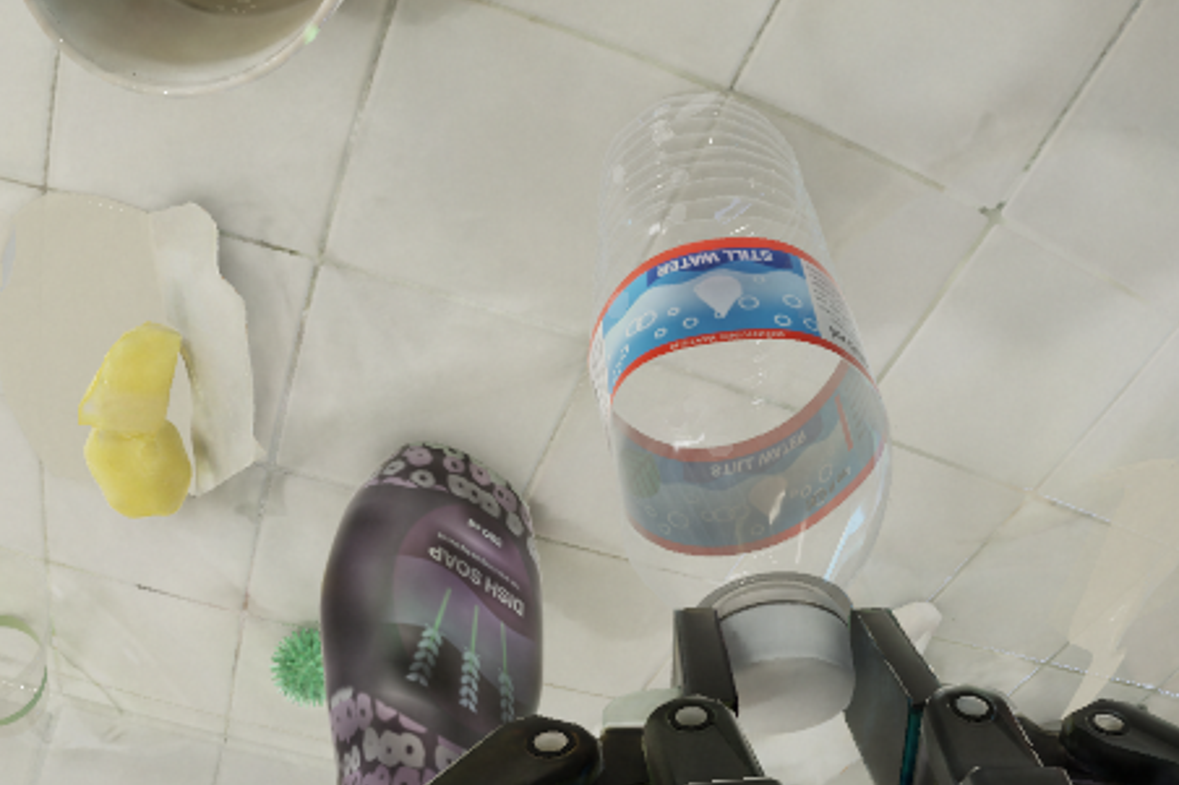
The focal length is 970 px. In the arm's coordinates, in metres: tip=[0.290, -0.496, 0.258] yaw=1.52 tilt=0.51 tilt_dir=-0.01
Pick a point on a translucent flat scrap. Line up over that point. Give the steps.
Translucent flat scrap: pixel (1146, 525)
Where the gripper would land: (685, 179)
Gap right in the image ≈ 0.251 m
Gap up in the image ≈ -0.187 m
Image right, in the arm's axes = (cos(yaw), sin(yaw)) = (cos(1.52), sin(1.52)) = (0.051, 0.999)
Image up, in the arm's axes = (-sin(yaw), cos(yaw)) = (-0.999, 0.051)
Move = gap right × image right + gap up × image up = 0.251 × (0.051, 0.999) + (-0.187) × (-0.999, 0.051) = (0.200, 0.241) m
Goal = tip + move = (0.290, -0.496) + (0.200, 0.241) = (0.490, -0.255) m
Length of the move = √(0.200² + 0.241²) = 0.313 m
Lined up to begin with (within 0.02 m)? 0.313 ≥ 0.02, so no
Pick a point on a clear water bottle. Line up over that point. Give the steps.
Clear water bottle: pixel (695, 348)
Where the gripper would land: (685, 179)
Gap right in the image ≈ -0.011 m
Gap up in the image ≈ 0.026 m (measured parallel to the ground, though from here the point appears below the landing spot)
Image right, in the arm's axes = (cos(yaw), sin(yaw)) = (cos(1.52), sin(1.52)) = (0.051, 0.999)
Image up, in the arm's axes = (-sin(yaw), cos(yaw)) = (-0.999, 0.051)
Move = gap right × image right + gap up × image up = -0.011 × (0.051, 0.999) + 0.026 × (-0.999, 0.051) = (-0.027, -0.010) m
Goal = tip + move = (0.290, -0.496) + (-0.027, -0.010) = (0.263, -0.506) m
Length of the move = √((-0.027)² + (-0.010)²) = 0.029 m
Lined up to begin with (within 0.02 m)? 0.029 ≥ 0.02, so no
